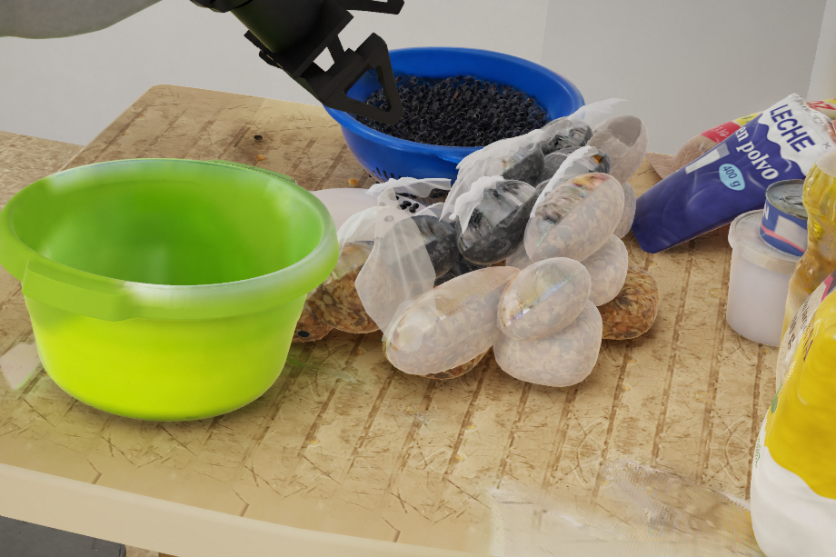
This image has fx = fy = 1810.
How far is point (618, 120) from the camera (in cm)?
171.5
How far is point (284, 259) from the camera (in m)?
1.50
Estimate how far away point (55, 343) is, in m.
1.38
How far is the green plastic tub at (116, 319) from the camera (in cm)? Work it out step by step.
Real span ≈ 21.3 cm
Edge pixels: (21, 289), (313, 289)
Span in pixels = 313 − 21 = 292 px
Depth = focal length × real span ÷ span in pixels = 1810 × 21.3 ÷ 292 = 132.0 cm
